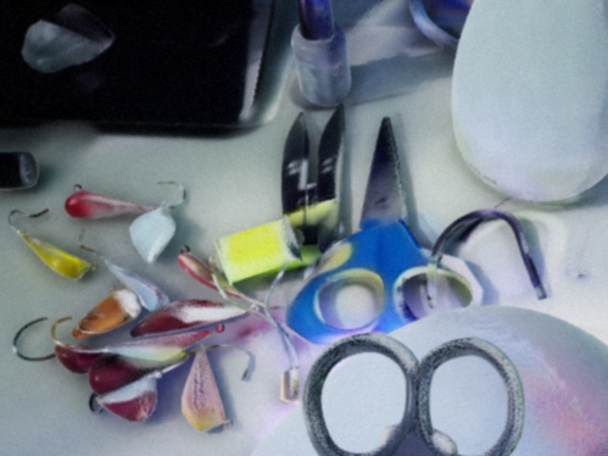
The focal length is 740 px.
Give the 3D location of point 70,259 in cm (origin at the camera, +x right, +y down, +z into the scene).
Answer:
(-10.7, 1.6, 36.1)

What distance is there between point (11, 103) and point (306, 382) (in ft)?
1.064

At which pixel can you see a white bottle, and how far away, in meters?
[539,64], 0.290 meters

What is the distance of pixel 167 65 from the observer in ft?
1.404

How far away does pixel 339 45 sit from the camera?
385 millimetres

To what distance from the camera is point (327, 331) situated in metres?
0.327

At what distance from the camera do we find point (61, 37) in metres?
0.438

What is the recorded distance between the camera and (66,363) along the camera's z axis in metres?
0.330

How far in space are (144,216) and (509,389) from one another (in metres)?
0.248

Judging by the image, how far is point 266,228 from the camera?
1.131 ft

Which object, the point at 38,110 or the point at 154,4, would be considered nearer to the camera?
the point at 38,110

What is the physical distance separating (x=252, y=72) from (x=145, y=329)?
0.516 ft

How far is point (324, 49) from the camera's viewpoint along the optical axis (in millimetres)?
383

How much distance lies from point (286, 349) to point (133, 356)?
6.5 cm

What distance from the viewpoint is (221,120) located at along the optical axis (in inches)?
16.07

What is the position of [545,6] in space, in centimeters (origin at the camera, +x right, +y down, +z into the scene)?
(8.9, -8.1, 27.6)
